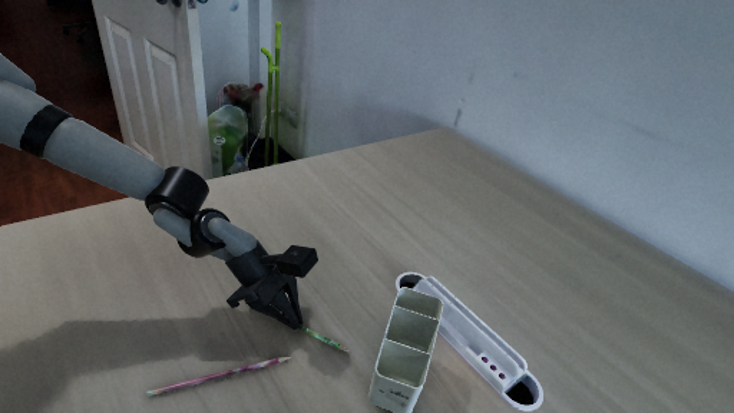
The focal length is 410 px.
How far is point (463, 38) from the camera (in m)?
1.239
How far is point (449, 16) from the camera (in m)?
1.259
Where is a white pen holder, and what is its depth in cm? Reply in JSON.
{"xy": [409, 306], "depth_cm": 58.6}
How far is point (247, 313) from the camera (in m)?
0.640
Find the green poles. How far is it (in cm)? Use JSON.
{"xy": [268, 96], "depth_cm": 180.2}
